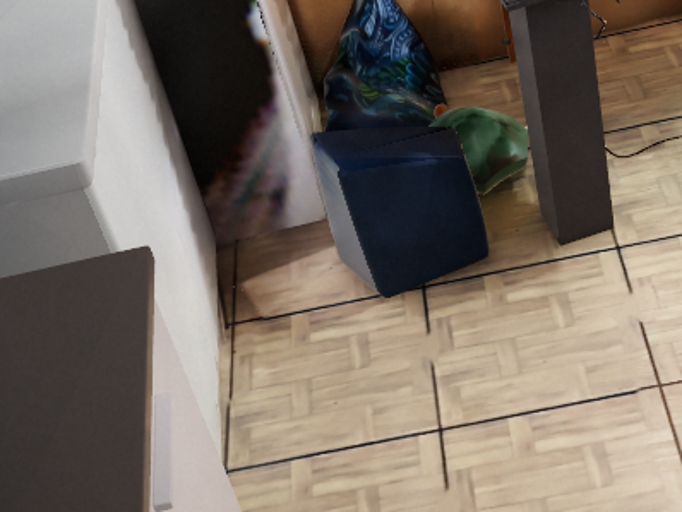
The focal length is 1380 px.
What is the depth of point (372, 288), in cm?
316.0
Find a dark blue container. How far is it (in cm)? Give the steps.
Position in the image: (384, 194)
Endpoints: (383, 128), (422, 283)
Apparent span = sqrt((422 - 383)**2 + (283 - 128)**2) = 160 px
True span ~ 36.5 cm
Depth = focal length * true span / apparent span = 1380 * 36.5 / 160 = 314.8 cm
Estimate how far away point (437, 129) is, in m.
3.130
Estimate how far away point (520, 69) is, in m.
2.972
